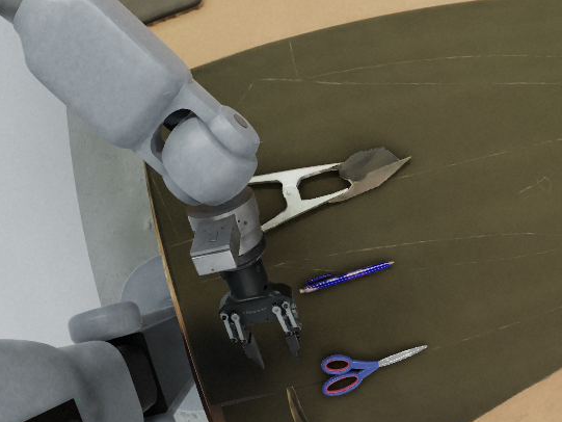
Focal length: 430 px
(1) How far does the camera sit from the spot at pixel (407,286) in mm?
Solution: about 646 mm
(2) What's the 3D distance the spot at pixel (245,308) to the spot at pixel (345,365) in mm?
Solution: about 241 mm
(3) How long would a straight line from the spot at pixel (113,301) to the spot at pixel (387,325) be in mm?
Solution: about 1375 mm
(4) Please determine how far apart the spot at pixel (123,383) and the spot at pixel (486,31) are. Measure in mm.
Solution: about 844 mm
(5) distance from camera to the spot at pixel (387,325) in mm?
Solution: about 645 mm
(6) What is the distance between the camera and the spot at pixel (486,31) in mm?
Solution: about 667 mm
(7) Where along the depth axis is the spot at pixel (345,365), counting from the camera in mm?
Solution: about 649 mm
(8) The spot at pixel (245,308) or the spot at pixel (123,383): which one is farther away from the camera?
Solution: the spot at pixel (123,383)
